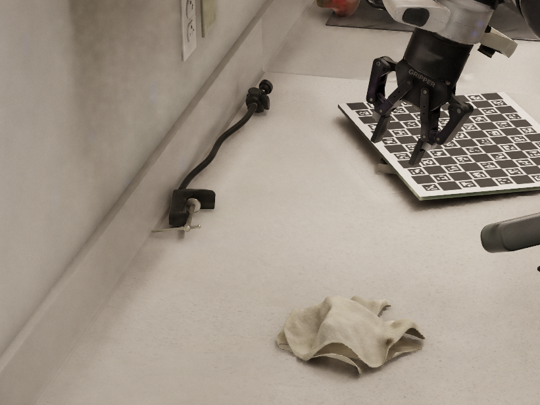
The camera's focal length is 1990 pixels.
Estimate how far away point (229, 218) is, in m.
2.94
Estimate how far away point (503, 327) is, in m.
2.65
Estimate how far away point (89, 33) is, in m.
2.59
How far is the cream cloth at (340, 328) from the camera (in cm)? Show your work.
True size ≈ 17.9 cm
Endpoints: (289, 315), (420, 349)
Apparent size = sqrt((420 - 289)^2 + (349 - 315)^2) = 135 px
Distance from the camera = focal length * true size / apparent size = 1990 * 17.9 / 135 = 263.9 cm
